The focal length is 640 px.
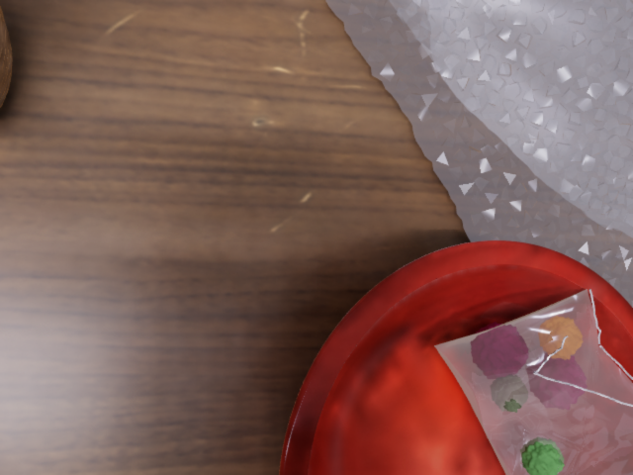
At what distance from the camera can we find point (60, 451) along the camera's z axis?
0.23m

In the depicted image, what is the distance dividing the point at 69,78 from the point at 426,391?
188 mm

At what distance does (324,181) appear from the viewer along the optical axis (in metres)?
0.27

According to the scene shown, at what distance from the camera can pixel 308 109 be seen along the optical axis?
0.868 ft

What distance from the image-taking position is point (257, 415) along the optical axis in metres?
0.25

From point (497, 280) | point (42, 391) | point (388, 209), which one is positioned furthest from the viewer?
point (388, 209)

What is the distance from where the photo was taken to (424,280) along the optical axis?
21.6cm

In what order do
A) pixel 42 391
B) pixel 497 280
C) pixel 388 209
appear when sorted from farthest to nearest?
pixel 388 209 > pixel 497 280 > pixel 42 391

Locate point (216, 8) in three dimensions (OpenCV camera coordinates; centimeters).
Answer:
(-4.0, -9.1, 25.5)

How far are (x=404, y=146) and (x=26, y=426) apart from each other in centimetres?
18.3

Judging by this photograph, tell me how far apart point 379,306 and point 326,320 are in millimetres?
55

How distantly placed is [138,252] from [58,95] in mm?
64

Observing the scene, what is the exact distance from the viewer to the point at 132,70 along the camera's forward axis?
24.2cm

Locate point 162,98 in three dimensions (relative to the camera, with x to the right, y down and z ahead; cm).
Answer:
(-5.9, -5.3, 24.5)

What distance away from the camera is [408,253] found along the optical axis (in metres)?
0.28

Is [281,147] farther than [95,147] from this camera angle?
Yes

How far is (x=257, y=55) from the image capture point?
259mm

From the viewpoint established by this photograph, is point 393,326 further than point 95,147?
Yes

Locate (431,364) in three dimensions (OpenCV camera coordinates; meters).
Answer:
(0.049, 0.054, 0.272)

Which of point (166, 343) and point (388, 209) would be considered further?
point (388, 209)

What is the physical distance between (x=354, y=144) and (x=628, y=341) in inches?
5.25

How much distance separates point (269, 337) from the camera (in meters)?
0.25

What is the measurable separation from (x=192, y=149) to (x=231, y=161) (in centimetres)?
1.6
